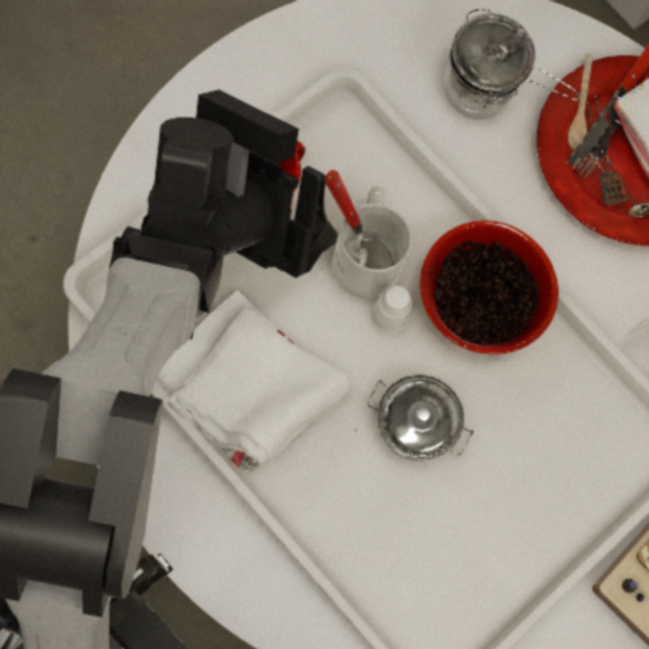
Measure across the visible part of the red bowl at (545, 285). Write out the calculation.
Physical span ≈ 16.2 cm
Opposite edges: (440, 238), (538, 337)
Apparent span = √((538 - 440)² + (337 - 238)²) = 139 px
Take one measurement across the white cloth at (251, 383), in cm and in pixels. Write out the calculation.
Physical span ≈ 14.8 cm
Opposite edges: (204, 435), (291, 340)
Apparent span = √((291 - 204)² + (435 - 340)²) = 129 px
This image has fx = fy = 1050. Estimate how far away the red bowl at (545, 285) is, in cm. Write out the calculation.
Depth = focal length × physical span / apparent span = 1050 × 16.2 / 139 = 122.4 cm
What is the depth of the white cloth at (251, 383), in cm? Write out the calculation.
Depth = focal length × physical span / apparent span = 1050 × 14.8 / 129 = 120.5 cm
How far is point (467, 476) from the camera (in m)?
1.212
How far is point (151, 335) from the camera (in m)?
0.693
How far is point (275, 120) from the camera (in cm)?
86.4
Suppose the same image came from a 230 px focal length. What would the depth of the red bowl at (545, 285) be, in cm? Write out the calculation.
Depth = focal length × physical span / apparent span = 230 × 16.2 / 139 = 26.8 cm
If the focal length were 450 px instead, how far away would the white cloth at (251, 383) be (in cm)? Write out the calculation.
Depth = focal length × physical span / apparent span = 450 × 14.8 / 129 = 51.6 cm
